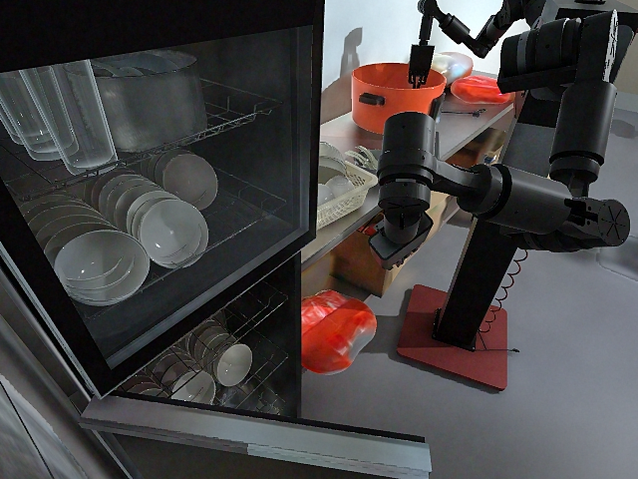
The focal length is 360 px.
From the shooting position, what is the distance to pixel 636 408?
149.6 centimetres

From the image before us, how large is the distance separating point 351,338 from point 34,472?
118.7 centimetres

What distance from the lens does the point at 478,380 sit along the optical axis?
154.0 cm

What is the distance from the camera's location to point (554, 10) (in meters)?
0.871

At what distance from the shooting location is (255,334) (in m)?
1.160

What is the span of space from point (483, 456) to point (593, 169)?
4.000 feet

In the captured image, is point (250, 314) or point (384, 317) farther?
point (384, 317)

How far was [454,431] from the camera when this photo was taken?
1411 millimetres

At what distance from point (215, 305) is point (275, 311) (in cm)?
41.9

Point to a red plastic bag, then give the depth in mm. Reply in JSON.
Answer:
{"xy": [332, 330], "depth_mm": 1387}

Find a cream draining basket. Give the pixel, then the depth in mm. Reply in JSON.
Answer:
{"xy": [370, 179], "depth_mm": 1170}

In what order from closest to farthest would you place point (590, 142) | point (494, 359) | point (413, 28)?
point (590, 142) < point (494, 359) < point (413, 28)

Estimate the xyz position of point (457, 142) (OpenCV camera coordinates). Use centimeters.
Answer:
(61.8, -43.5, 163.3)

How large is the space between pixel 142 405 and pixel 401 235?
41.6 cm

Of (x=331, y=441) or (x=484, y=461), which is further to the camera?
(x=484, y=461)

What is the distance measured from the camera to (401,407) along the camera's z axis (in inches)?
58.29

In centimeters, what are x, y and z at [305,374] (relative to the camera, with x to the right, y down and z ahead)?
(-5.9, 58.7, 158.6)

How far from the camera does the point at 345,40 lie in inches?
64.75

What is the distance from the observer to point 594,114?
55.9 centimetres
